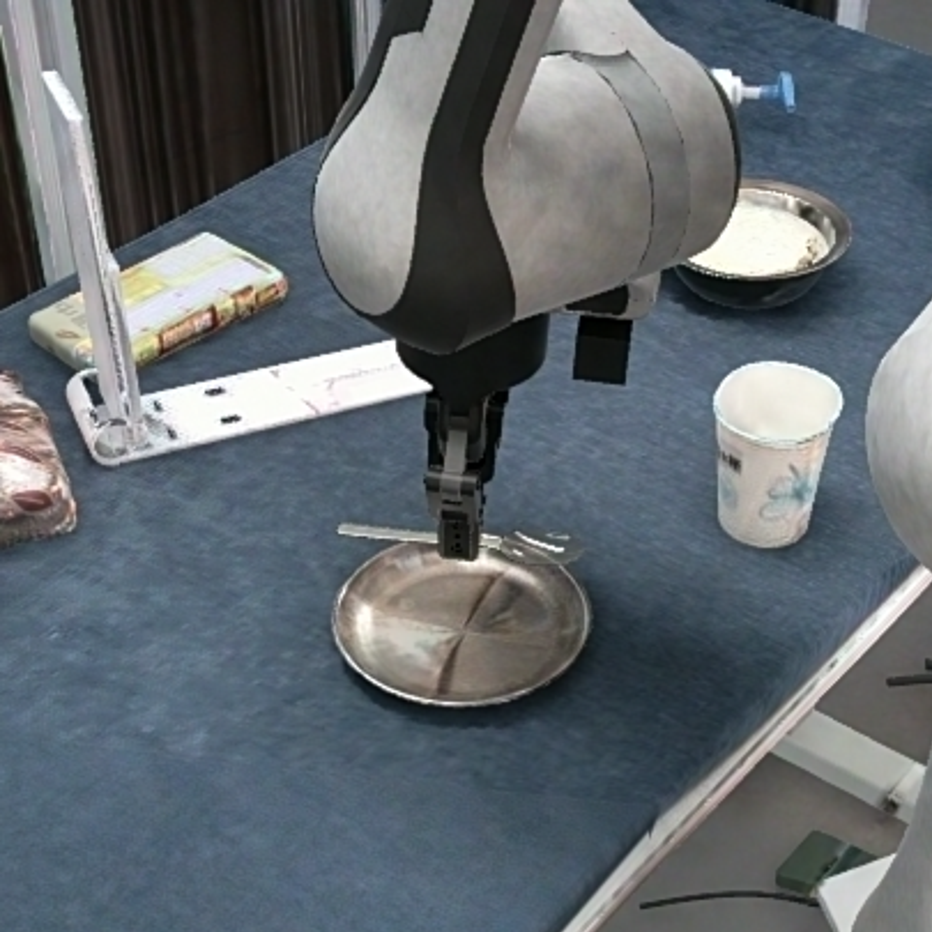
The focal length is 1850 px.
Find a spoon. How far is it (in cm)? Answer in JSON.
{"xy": [521, 544], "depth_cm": 99.9}
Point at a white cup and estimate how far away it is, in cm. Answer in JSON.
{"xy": [778, 413], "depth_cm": 107.3}
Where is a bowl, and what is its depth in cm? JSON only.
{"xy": [735, 295], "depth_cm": 123.1}
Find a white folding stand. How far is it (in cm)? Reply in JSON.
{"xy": [123, 422], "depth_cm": 108.2}
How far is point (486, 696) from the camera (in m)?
0.962
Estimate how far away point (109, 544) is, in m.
1.045
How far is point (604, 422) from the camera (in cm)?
115.1
